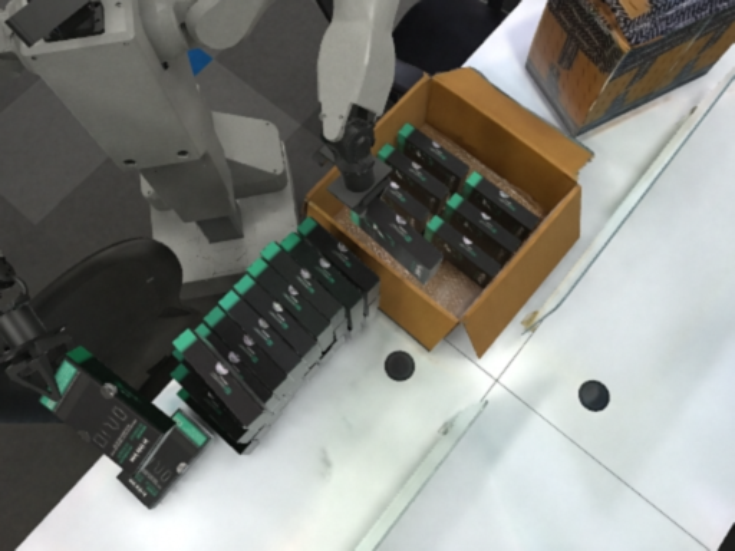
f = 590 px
Give the depth of the black box at (125, 428) relative to the camera.
(a) 320 centimeters
(b) 212 centimeters
(c) 140 centimeters
(d) 93 centimeters
-> d
The open brown cardboard box at (455, 104) — depth?
(a) 286 centimeters
(b) 558 centimeters
(c) 147 centimeters
(d) 1089 centimeters
-> c
Where along the depth axis is point (605, 317), counting from the camera?
(a) 47 centimeters
(b) 265 centimeters
(c) 83 centimeters
(d) 148 centimeters
-> d
Identify the one closer to the camera: the frosted glass divider at (527, 323) or point (297, 345).
(a) point (297, 345)
(b) the frosted glass divider at (527, 323)
-> a
What's the as-the-crow-flies distance from the frosted glass divider at (527, 323) to point (605, 317)?
(a) 21 centimeters
(b) 12 centimeters
(c) 36 centimeters
(d) 7 centimeters
-> a
